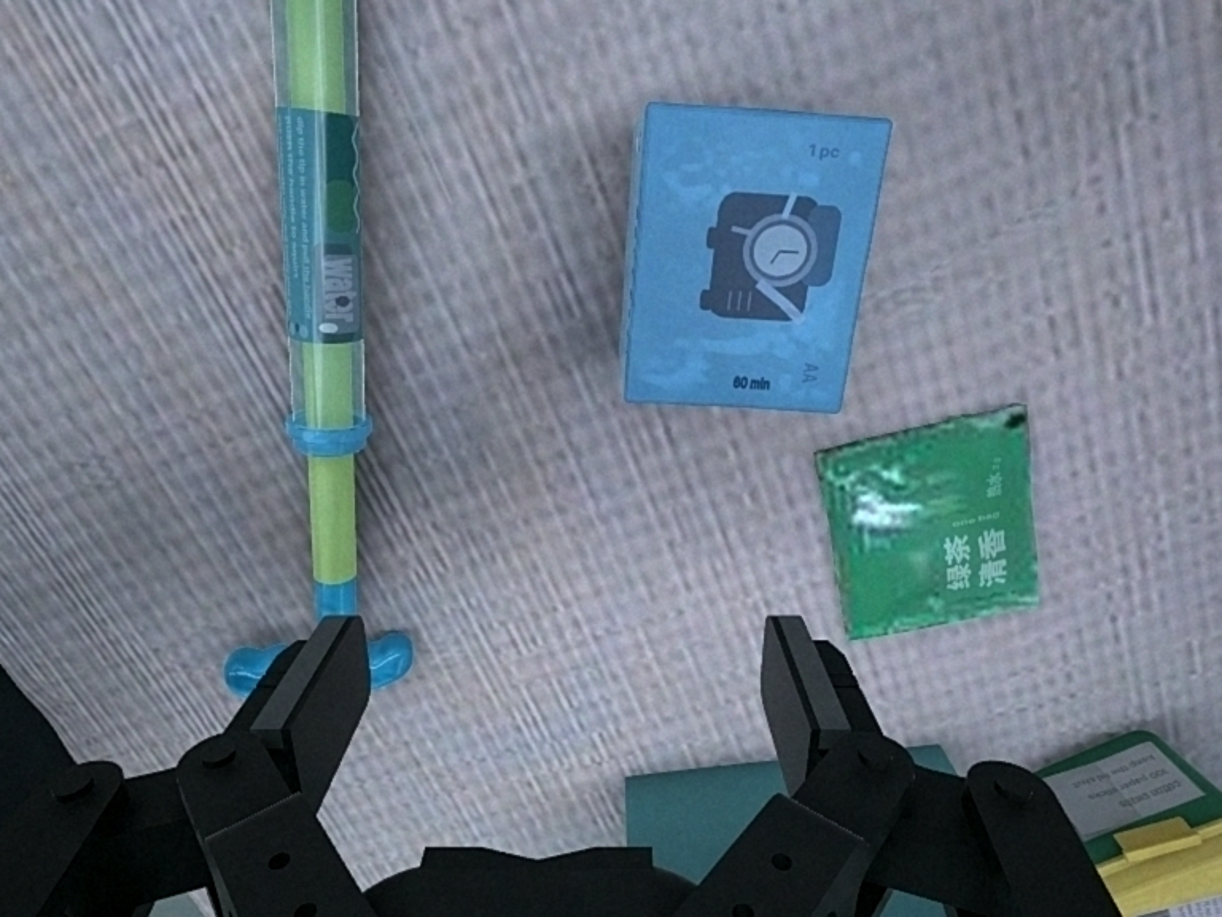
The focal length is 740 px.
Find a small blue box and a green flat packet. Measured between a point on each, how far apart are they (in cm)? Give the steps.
Small blue box: at (758, 303), depth: about 22.2 cm
Green flat packet: at (902, 565), depth: about 33.4 cm
Gap across the image: about 12.8 cm
Depth gap = 33.4 - 22.2 = 11.2 cm
Total distance = sqrt(gap across the image^2 + depth gap^2) = sqrt(12.8^2 + 11.2^2) = 17.0 cm
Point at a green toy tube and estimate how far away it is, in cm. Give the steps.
Position in the image: (333, 215)
Edge pixels: (286, 313), (362, 310)
Size in pixels = sqrt((362 - 286)^2 + (313 - 310)^2) = 76 px
Actual size: about 2.7 cm
Depth = focal length * actual size / size in pixels = 740 * 2.7 / 76 = 26.3 cm
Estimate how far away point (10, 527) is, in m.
0.333
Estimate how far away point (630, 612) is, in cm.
35.0
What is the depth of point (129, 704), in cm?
36.6
